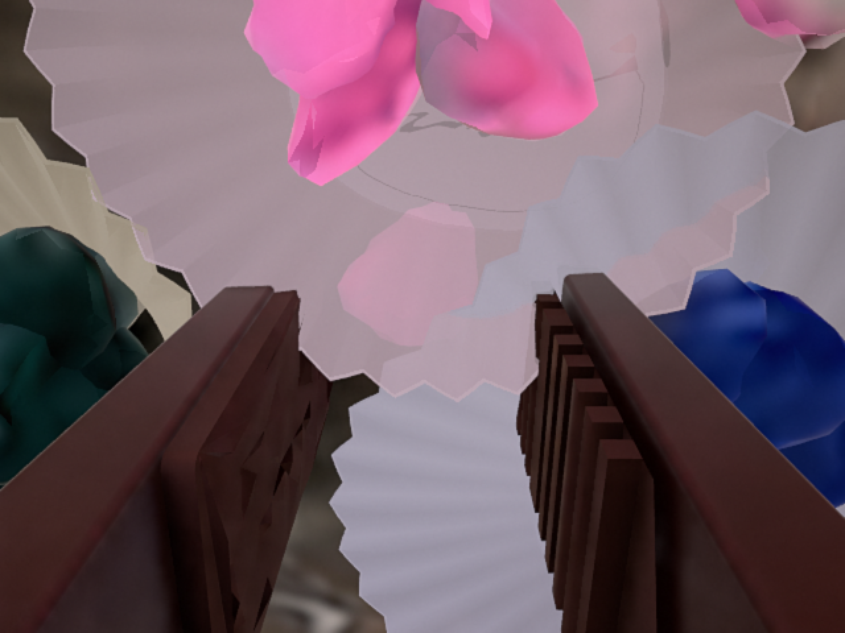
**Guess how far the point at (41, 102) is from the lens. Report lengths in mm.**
80 mm

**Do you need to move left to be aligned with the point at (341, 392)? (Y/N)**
Y

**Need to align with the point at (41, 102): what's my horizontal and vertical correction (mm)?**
left by 48 mm, then up by 26 mm

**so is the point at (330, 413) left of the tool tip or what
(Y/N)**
Y

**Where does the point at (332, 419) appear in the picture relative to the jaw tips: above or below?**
below

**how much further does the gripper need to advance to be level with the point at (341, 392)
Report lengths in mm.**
8 mm

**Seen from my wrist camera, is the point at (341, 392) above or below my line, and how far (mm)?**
down by 13 mm

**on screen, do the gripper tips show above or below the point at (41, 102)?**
below

